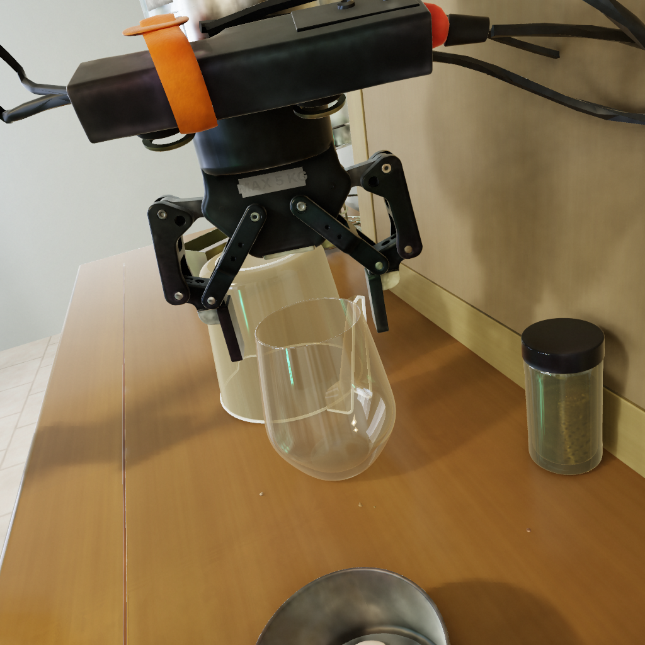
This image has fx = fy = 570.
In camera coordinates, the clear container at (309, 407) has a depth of 335 mm.
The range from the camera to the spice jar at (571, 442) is 331 mm.
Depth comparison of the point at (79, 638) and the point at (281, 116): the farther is the point at (79, 638).
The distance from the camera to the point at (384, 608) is 265 mm.
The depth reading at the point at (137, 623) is 311 mm.
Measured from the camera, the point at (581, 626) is 261 mm away.
